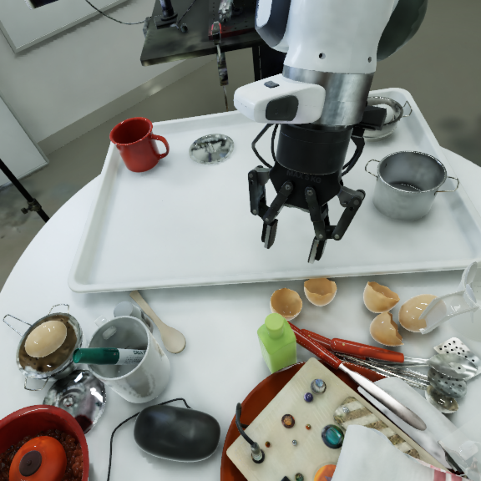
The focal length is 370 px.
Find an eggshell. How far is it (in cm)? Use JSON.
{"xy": [281, 301], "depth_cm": 54.1}
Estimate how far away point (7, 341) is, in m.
0.597
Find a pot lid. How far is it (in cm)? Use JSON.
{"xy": [210, 149], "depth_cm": 79.3}
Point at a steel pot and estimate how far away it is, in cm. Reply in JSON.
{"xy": [409, 181], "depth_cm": 63.3}
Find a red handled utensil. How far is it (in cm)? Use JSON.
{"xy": [389, 404], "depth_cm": 41.8}
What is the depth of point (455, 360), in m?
0.454
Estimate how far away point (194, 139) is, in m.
0.830
